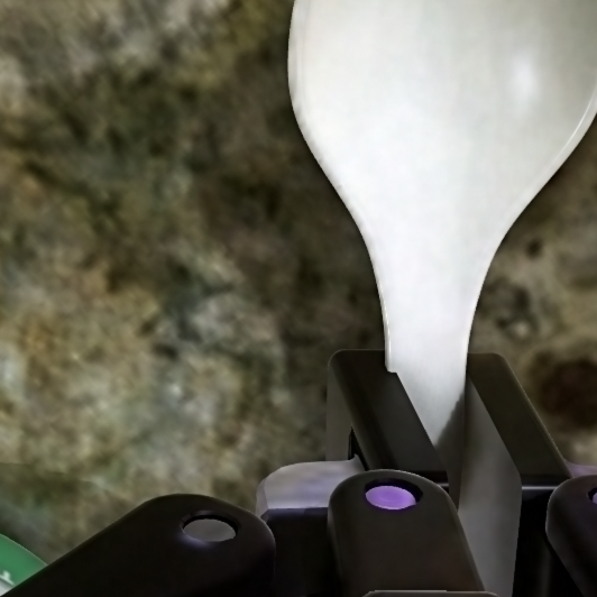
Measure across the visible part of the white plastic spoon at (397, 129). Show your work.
Real size ≈ 3.2 cm
Edge pixels: (289, 92), (547, 182)
Apparent size = √((547 - 289)² + (182 - 92)²) = 273 px
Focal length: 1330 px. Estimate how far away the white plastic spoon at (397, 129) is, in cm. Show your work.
Depth = focal length × real size / apparent size = 1330 × 3.2 / 273 = 15.6 cm
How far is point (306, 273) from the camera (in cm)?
17.9
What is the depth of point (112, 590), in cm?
10.9
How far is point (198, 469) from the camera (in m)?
0.19
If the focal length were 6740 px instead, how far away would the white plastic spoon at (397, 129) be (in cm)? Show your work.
Depth = focal length × real size / apparent size = 6740 × 3.2 / 273 = 79.0 cm
